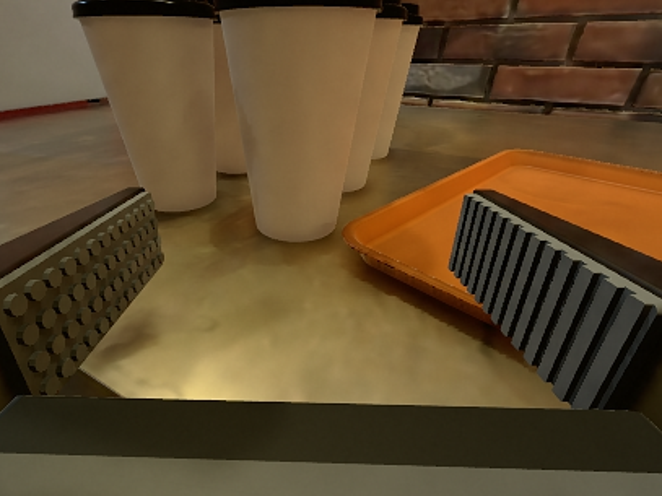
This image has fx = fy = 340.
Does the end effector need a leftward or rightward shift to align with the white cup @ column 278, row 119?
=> I'd say left.
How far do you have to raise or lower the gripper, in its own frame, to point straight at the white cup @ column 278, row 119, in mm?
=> You'd move 22mm up.
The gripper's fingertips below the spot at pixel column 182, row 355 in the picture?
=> No.
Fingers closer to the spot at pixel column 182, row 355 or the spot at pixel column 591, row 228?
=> The answer is the spot at pixel column 182, row 355.
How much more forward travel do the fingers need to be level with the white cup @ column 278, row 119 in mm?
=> Approx. 97mm.
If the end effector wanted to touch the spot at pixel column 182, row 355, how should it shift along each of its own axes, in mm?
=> Move 52mm left, 68mm down and 12mm forward.
